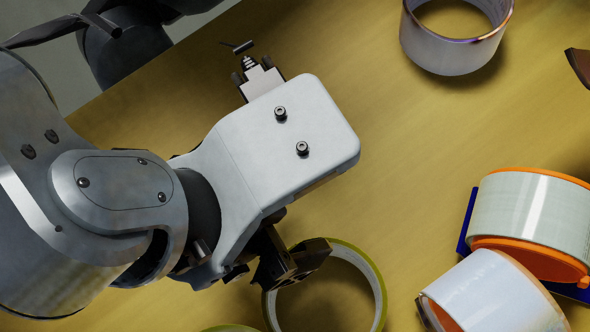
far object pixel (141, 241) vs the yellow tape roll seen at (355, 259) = The yellow tape roll seen at (355, 259).
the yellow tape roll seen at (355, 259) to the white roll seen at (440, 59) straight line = 179 millimeters.
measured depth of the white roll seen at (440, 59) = 437 millimeters.
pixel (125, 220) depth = 192 millimeters.
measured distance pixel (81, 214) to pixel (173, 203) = 42 millimeters.
